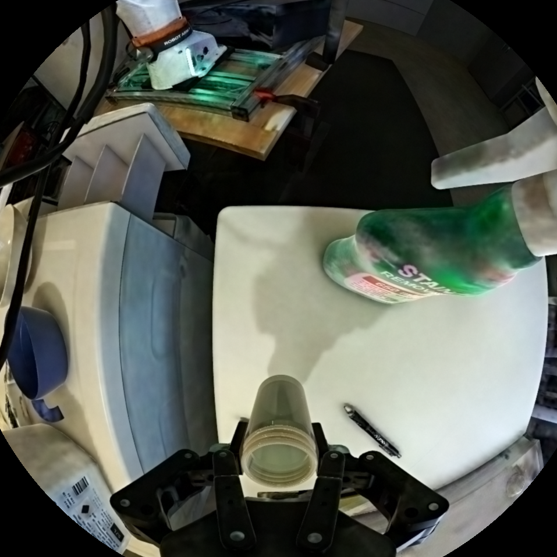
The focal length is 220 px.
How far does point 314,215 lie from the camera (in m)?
0.254

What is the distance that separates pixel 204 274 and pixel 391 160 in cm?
149.4

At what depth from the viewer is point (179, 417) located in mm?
330

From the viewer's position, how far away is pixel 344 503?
0.662 ft

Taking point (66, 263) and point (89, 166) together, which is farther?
point (89, 166)

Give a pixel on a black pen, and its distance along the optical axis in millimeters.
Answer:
[379, 438], 214 millimeters

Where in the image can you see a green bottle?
(485,253)

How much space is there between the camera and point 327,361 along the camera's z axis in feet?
0.776

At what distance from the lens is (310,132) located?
0.395 metres

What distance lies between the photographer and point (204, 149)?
128.2 cm

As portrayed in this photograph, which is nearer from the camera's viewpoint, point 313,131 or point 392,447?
point 392,447

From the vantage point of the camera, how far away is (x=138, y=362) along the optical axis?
22.9 cm

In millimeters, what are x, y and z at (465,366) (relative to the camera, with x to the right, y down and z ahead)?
(279, 133, 231)

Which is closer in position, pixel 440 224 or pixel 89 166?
pixel 440 224

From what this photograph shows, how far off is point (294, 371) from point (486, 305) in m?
0.316

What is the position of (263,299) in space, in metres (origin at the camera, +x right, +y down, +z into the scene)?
(-0.016, 0.023, 0.244)

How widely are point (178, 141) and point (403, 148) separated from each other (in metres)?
1.674

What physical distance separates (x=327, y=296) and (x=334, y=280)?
19mm

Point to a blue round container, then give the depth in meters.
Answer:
[51, 343], 0.138 meters

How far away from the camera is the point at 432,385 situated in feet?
0.755

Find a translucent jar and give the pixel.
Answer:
(271, 460)
